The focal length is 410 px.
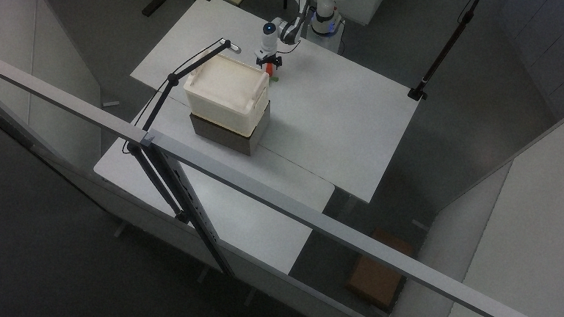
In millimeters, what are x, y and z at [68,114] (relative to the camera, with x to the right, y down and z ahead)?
(-1308, -268, 2497)

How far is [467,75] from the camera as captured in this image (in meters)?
3.493

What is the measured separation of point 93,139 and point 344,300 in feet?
6.762

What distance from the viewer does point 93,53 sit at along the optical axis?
3.444m

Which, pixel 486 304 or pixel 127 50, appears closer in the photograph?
pixel 486 304

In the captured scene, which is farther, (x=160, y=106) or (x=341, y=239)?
(x=160, y=106)

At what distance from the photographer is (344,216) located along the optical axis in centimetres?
271.0

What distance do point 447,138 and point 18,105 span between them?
2.877m

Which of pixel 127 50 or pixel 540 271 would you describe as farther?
pixel 127 50

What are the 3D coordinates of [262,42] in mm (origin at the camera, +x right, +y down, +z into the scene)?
(-106, -628, 2213)

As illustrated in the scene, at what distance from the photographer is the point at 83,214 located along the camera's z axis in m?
2.881

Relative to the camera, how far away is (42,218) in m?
2.860

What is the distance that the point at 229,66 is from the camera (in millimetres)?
2000

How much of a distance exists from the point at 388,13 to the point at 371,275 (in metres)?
2.419

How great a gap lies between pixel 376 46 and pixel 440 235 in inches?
71.62

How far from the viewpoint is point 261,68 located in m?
2.438

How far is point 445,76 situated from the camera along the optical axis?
11.412 ft
